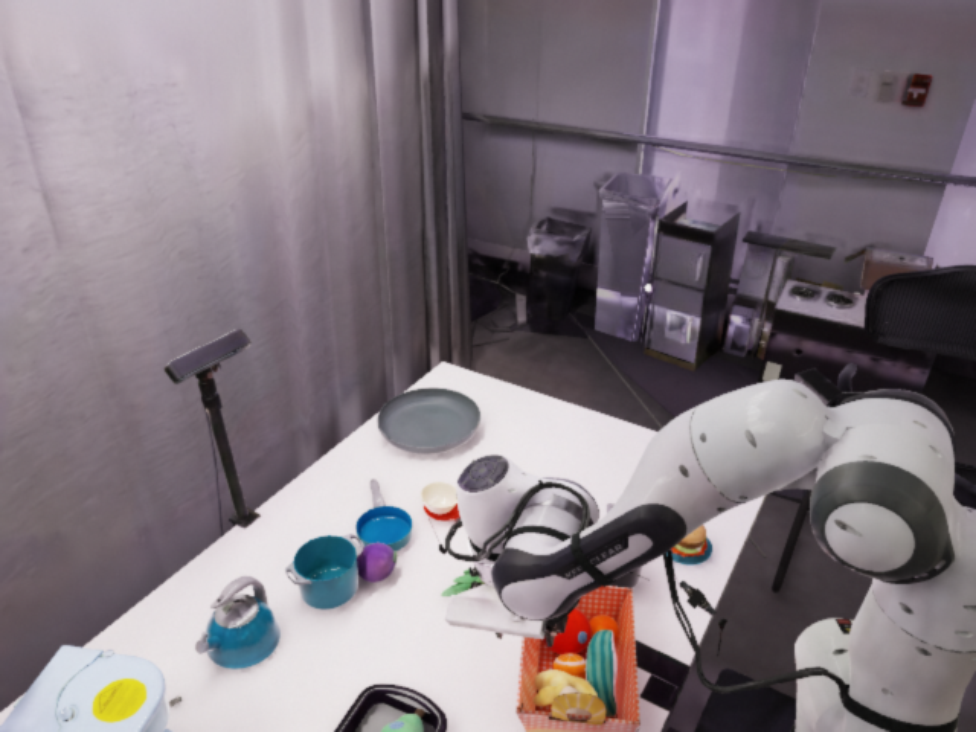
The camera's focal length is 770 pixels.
The teal pot has a width of 0.4 feet.
The segment joining the teal kettle @ column 234, row 645 and the teal pot @ column 328, row 577 has a length of 0.8 feet.
Looking at the teal kettle @ column 234, row 645 and the large dark grey plate @ column 435, row 410, the camera sits closer to the teal kettle.
